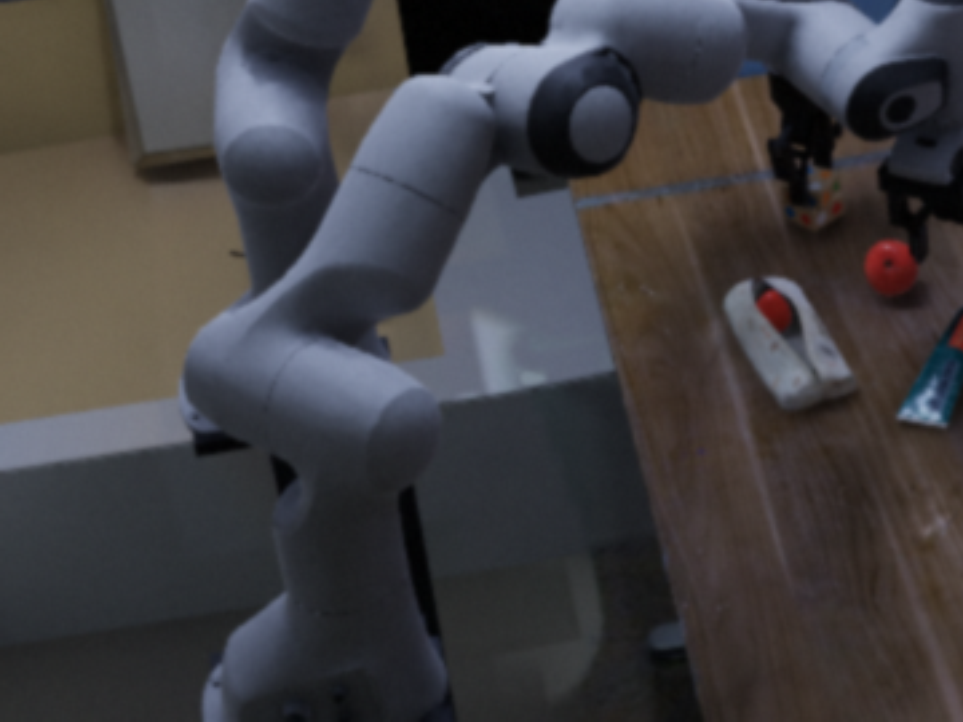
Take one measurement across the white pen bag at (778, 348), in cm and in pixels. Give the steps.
Actual size ≈ 8.5 cm
Endpoints: (751, 365), (820, 323)
Apparent size = √((820 − 751)² + (365 − 323)²) = 81 px
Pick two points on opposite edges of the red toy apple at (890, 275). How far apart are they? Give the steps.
Actual size ≈ 5.9 cm
Endpoints: (890, 240), (890, 296)
Apparent size = 296 − 240 = 56 px
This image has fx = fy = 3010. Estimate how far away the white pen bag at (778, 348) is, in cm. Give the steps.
Depth = focal length × actual size ÷ apparent size = 3010 × 8.5 ÷ 81 = 315.9 cm
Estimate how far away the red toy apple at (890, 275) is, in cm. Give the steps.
Depth = focal length × actual size ÷ apparent size = 3010 × 5.9 ÷ 56 = 317.1 cm
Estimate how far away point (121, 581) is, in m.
4.172
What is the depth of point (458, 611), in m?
4.183
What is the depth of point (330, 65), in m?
2.974
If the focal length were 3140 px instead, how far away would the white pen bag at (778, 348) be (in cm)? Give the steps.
Depth = focal length × actual size ÷ apparent size = 3140 × 8.5 ÷ 81 = 329.5 cm
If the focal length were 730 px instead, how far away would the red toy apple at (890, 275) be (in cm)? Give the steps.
Depth = focal length × actual size ÷ apparent size = 730 × 5.9 ÷ 56 = 76.9 cm
